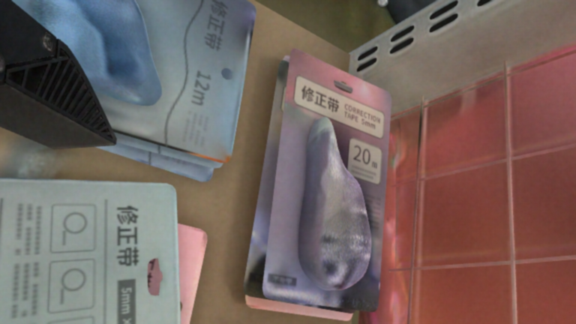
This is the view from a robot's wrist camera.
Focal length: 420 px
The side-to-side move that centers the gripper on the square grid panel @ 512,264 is 19.7 cm to the right.
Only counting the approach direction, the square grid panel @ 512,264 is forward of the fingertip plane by 5.5 cm.
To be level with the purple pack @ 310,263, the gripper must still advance 4.8 cm.
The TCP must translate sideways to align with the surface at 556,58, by 23.4 cm to the right.
